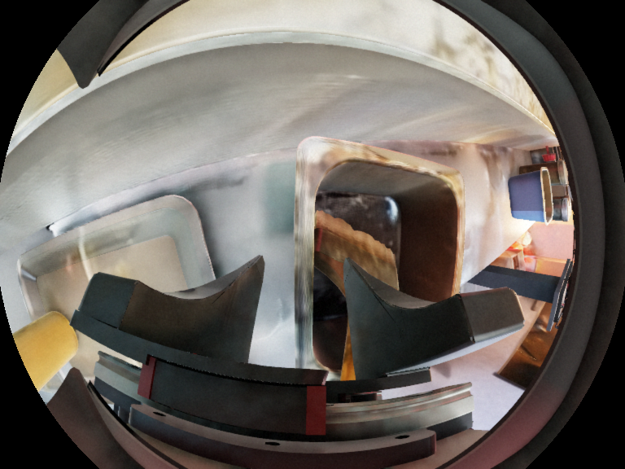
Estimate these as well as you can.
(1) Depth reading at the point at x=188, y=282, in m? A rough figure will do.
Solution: 0.19 m.
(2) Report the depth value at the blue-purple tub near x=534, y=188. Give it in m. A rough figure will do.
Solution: 0.29 m.
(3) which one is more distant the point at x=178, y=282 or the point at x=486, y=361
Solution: The point at x=486, y=361.
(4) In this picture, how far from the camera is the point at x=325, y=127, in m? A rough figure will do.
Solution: 0.16 m.
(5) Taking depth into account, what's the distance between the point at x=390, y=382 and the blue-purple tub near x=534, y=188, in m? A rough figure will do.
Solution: 0.54 m.
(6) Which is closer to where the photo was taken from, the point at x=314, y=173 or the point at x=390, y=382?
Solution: The point at x=390, y=382.
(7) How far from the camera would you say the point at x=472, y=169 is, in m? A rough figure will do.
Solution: 0.31 m.
